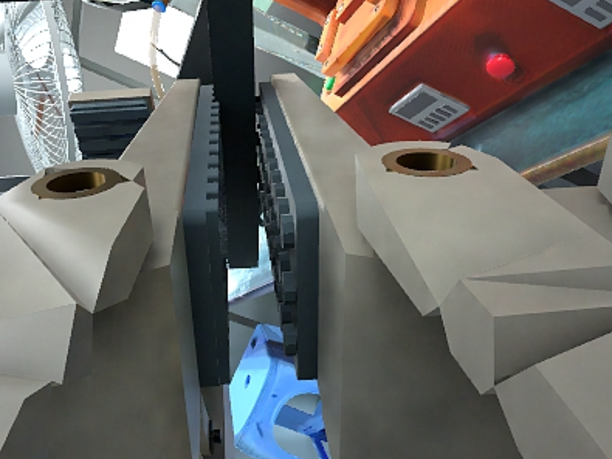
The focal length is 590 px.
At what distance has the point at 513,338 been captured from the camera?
25 mm

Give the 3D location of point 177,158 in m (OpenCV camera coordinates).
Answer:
(-0.013, -0.007, 0.060)

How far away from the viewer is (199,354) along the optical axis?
0.055m

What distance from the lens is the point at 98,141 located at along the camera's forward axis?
0.145 meters

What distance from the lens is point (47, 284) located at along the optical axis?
1.07 inches

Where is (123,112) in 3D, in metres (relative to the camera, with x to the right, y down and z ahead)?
(-0.045, -0.029, 0.141)

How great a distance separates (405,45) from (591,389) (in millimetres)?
500

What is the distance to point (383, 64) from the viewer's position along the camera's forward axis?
1.712 feet

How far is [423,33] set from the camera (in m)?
0.470

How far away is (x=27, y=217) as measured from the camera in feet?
0.111

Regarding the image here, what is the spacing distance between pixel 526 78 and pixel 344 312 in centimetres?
49.9

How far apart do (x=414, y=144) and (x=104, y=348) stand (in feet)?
0.088

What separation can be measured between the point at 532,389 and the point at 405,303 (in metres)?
0.018

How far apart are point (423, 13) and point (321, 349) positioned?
0.471m

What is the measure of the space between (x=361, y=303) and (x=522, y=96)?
519 mm

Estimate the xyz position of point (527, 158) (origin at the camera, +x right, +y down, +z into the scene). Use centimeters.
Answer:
(17.7, -5.7, 50.1)

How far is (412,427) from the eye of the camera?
0.046 metres

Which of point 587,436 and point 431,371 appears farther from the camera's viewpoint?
point 431,371

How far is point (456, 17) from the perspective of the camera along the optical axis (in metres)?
0.448
